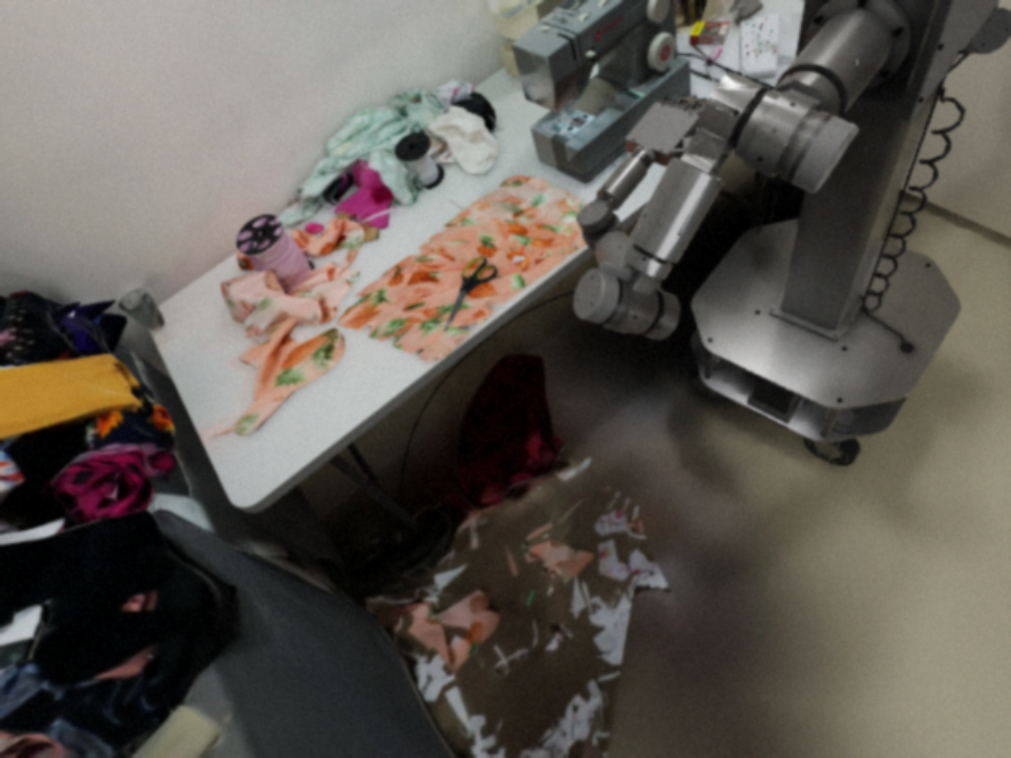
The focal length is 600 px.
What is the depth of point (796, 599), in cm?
153.3
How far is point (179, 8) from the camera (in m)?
1.214
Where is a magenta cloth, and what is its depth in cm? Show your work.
Position in the image: (378, 191)
Edge pixels: (358, 220), (377, 172)
Size in the image = sqrt((377 - 358)^2 + (220 - 172)^2) = 52 px
Physical size ≈ 13.0 cm
Depth = focal length * physical size / size in the image = 600 * 13.0 / 52 = 150.0 cm
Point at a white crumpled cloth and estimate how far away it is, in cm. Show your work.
Position in the image: (455, 138)
Edge pixels: (439, 164), (484, 125)
Size in the image = sqrt((484 - 439)^2 + (164 - 125)^2) = 60 px
Physical size ≈ 15.2 cm
Depth = focal length * physical size / size in the image = 600 * 15.2 / 60 = 152.0 cm
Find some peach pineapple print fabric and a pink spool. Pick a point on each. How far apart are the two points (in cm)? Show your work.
Peach pineapple print fabric: at (548, 225), depth ≈ 134.8 cm
Pink spool: at (264, 239), depth ≈ 134.9 cm
Offset in the image plane ≈ 64.5 cm
Depth offset = 134.9 - 134.8 = 0.1 cm
Total distance = sqrt(offset in the image plane^2 + depth offset^2) = sqrt(64.5^2 + 0.1^2) = 64.5 cm
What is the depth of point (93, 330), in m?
1.326
